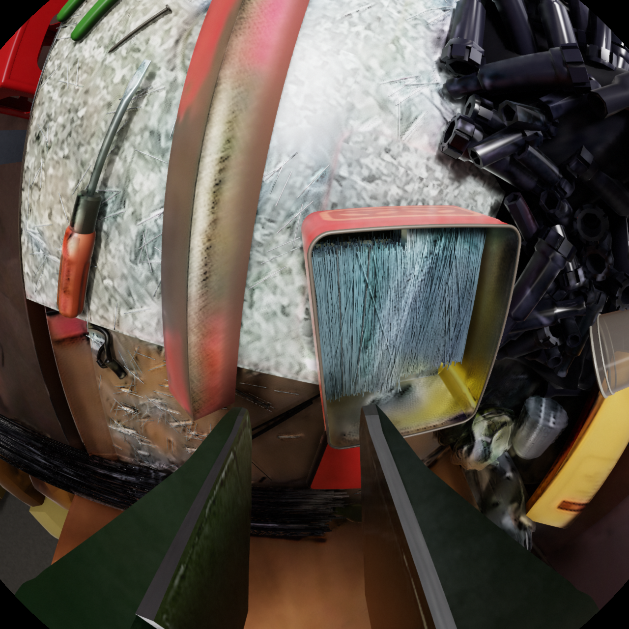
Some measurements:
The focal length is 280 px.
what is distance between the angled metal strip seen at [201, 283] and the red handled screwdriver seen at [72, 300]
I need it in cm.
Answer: approx. 9.3cm
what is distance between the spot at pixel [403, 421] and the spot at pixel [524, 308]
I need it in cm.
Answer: approx. 10.0cm
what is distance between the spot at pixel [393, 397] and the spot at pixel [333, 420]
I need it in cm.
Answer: approx. 4.5cm
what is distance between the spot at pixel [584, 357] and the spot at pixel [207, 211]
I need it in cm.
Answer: approx. 30.1cm
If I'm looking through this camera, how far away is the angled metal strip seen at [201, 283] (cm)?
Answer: approx. 13.0cm
